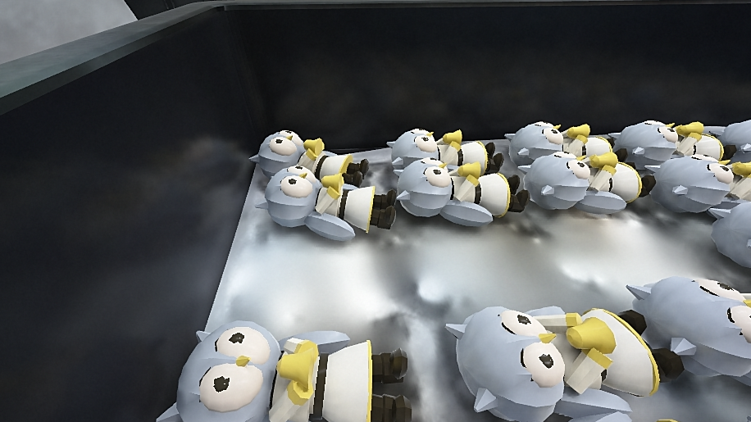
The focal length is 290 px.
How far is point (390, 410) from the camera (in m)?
0.073
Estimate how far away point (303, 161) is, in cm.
14.5
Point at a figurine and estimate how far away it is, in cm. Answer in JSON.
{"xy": [520, 356], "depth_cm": 7.0}
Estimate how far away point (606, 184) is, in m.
0.137
